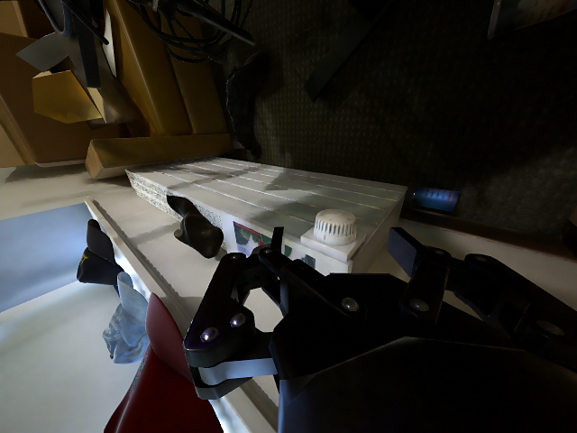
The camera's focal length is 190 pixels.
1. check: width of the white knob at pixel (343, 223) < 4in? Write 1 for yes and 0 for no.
1
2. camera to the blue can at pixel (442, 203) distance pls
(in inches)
23.8
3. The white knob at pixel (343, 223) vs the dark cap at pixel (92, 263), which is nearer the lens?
white knob
